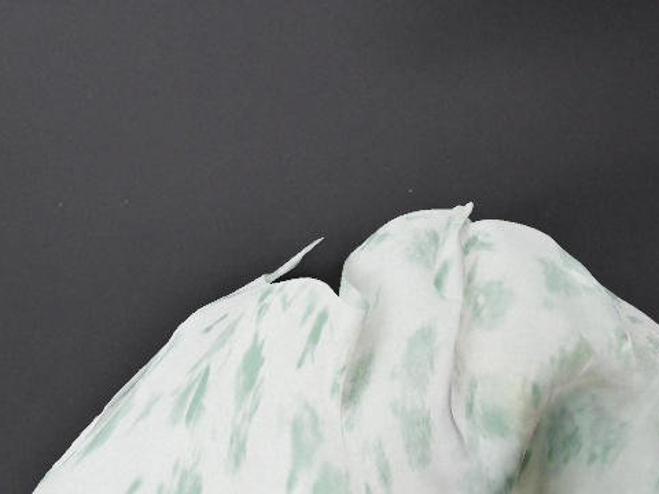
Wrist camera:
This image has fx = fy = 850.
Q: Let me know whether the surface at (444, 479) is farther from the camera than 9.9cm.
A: yes
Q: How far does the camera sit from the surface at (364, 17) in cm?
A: around 30.7cm
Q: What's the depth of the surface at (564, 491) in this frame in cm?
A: around 17.6cm
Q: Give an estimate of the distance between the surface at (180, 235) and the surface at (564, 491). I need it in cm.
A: around 15.2cm
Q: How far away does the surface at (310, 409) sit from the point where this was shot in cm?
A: around 17.4cm
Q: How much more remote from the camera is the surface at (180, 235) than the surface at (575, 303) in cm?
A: around 11.5cm
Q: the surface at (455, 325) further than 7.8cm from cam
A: yes
